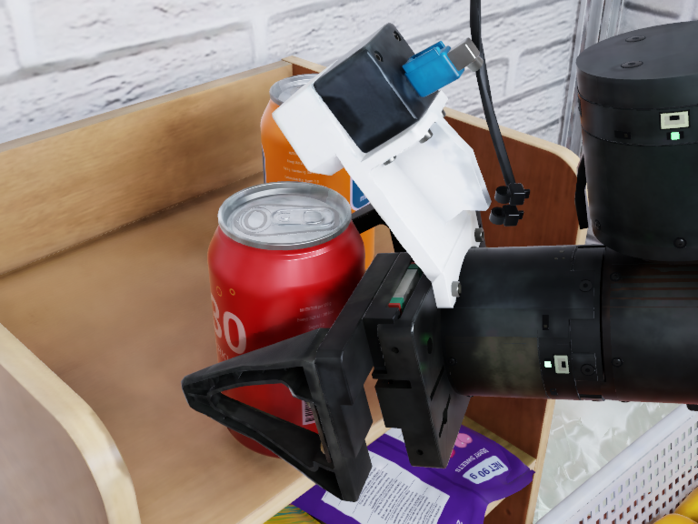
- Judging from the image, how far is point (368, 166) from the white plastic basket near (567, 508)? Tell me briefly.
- That's roughly 439 millimeters.
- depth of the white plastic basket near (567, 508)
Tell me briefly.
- Close to 619 millimeters.
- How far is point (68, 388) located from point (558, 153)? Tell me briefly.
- They're about 302 millimeters apart.
